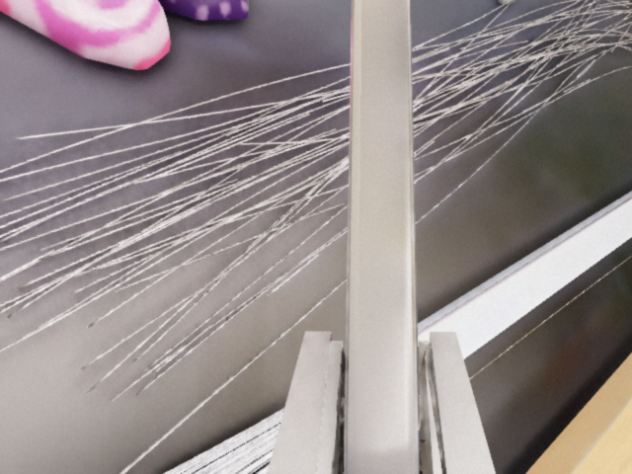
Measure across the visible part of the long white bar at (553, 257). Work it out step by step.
True span ≈ 2.9 cm
Endpoints: (545, 244), (569, 282)
Apparent span = √((569 - 545)² + (282 - 244)²) = 45 px
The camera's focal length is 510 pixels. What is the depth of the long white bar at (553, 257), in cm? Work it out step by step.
Depth = focal length · true span / apparent span = 510 · 2.9 / 45 = 32.9 cm
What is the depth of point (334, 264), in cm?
25.4
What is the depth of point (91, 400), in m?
0.189
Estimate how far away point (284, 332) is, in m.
0.232
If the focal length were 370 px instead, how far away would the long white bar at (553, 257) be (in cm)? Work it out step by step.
Depth = focal length · true span / apparent span = 370 · 2.9 / 45 = 23.8 cm
